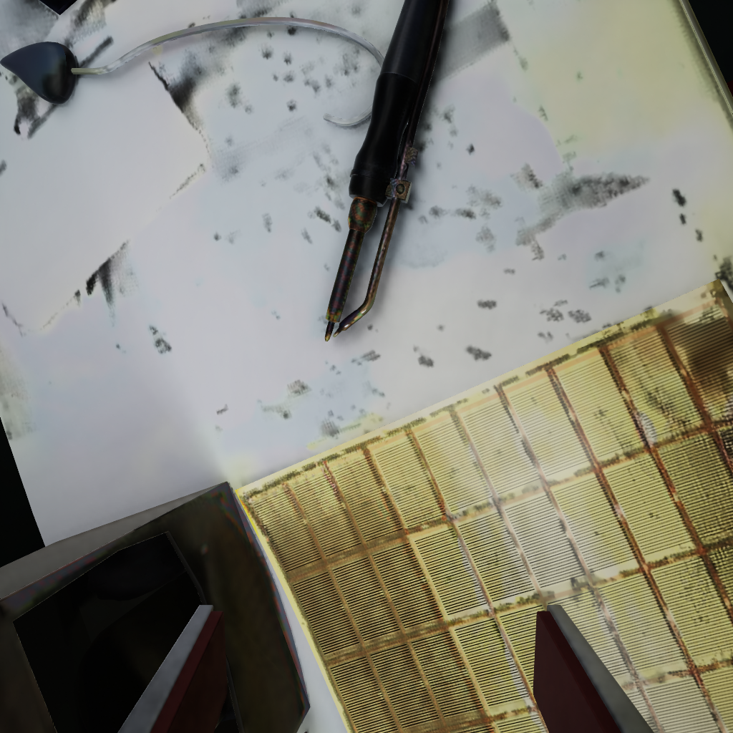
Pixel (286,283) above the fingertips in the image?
Yes.
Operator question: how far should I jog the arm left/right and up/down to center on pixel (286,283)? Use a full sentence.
You point straight at pixel (286,283) after moving 1.8 inches left and 3.8 inches up.
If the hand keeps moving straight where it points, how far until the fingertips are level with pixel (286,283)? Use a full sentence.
The approach-axis offset between the TCP and pixel (286,283) is 6.1 inches.
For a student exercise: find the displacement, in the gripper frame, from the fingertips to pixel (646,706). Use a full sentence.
The TCP reaches pixel (646,706) after a tool-frame translation of 4.9 inches right, 3.8 inches down and 3.6 inches forward.
